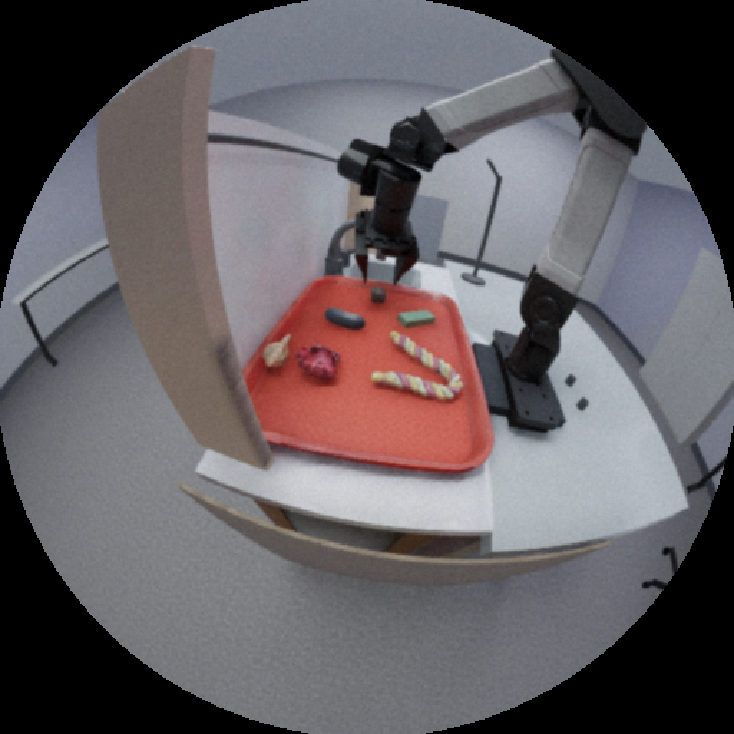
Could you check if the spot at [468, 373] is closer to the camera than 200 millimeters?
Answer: nope
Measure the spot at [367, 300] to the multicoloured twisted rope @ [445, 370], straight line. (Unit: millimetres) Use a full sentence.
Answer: Between the spot at [367, 300] and the multicoloured twisted rope @ [445, 370], the distance is 228 millimeters.
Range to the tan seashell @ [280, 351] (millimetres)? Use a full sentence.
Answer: Relative to the camera, the tan seashell @ [280, 351] sits at a depth of 298 millimeters.
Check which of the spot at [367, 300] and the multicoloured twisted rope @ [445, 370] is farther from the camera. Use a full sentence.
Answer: Between the spot at [367, 300] and the multicoloured twisted rope @ [445, 370], the more distant from the lens is the spot at [367, 300].
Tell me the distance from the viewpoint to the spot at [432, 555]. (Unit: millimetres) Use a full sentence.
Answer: Judging by eye, the spot at [432, 555] is 361 millimeters from the camera.
